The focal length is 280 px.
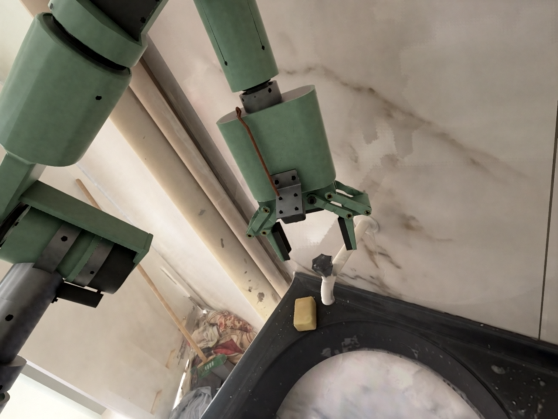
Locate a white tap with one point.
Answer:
[328,290]

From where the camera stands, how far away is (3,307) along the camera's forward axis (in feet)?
0.797

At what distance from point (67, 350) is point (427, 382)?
4.497 feet

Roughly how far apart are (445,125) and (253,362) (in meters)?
0.601

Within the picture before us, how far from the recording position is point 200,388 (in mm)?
1490

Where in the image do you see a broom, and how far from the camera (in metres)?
(172, 314), 1.508 metres

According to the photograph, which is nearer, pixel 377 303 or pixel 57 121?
pixel 57 121

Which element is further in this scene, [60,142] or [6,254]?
[6,254]

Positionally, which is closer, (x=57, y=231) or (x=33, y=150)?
(x=33, y=150)

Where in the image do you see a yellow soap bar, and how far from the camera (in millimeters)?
(300, 317), 638 millimeters

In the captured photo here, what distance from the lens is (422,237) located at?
415 millimetres

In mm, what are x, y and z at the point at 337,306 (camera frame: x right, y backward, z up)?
(138, -655, -229)

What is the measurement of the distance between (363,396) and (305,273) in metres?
0.290

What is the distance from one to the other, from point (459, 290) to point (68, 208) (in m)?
0.539

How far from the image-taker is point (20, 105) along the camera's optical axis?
7.46 inches

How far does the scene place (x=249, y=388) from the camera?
593mm

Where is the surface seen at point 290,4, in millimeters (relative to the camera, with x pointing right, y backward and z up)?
(12, -302, 223)

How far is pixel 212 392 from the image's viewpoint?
57.80 inches

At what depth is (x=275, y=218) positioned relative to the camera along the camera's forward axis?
0.320 m

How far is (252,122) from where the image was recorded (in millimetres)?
252
